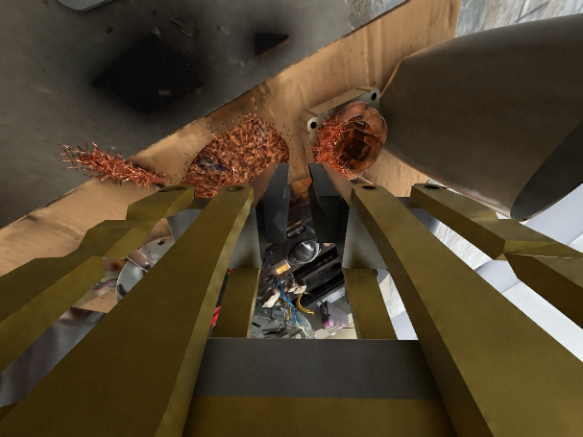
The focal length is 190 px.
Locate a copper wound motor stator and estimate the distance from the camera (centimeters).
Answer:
(354, 104), 15.9 centimeters

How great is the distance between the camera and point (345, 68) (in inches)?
7.34

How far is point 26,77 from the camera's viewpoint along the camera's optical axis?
1.273 feet

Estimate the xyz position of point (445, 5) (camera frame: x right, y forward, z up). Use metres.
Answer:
(0.150, 0.186, 0.208)

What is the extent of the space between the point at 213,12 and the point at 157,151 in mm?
478

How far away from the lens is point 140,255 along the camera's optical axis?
16.0 cm

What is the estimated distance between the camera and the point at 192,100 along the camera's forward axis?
1.653 ft

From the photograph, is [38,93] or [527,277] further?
[38,93]

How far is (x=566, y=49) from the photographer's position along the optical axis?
10.1cm

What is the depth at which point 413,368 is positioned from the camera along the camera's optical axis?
0.060 feet

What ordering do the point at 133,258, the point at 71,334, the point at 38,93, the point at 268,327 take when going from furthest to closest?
the point at 38,93, the point at 268,327, the point at 133,258, the point at 71,334

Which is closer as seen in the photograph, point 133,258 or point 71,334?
point 71,334

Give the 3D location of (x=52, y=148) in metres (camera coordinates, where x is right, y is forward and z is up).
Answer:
(-0.575, 0.461, 0.169)

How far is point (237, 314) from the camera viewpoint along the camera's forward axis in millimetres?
49

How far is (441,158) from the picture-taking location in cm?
15.8

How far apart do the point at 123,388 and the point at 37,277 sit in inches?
0.90

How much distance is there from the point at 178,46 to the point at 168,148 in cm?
44.9

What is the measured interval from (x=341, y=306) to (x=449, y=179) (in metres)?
0.28
